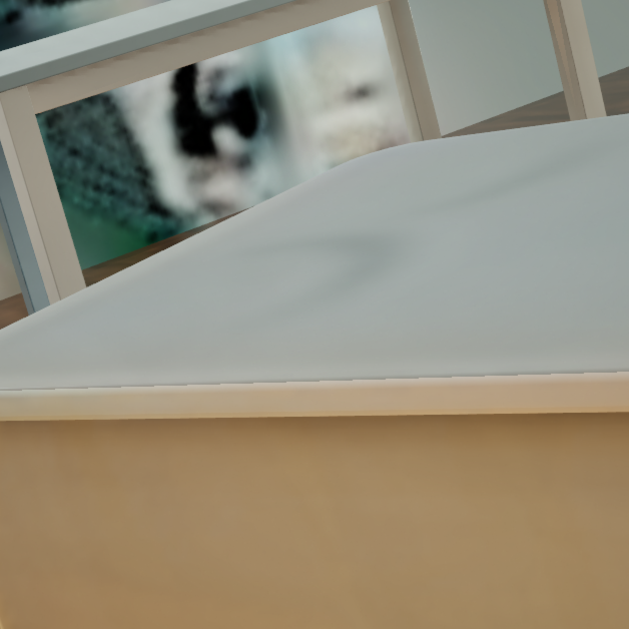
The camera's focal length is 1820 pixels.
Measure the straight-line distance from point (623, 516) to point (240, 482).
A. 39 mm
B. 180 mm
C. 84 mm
C. 84 mm

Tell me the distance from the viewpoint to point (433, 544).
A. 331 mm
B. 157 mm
A. 331 mm

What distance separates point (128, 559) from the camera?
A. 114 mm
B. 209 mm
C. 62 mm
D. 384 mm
D. 384 mm

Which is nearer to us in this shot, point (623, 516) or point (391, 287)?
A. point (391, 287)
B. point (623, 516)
B. point (623, 516)

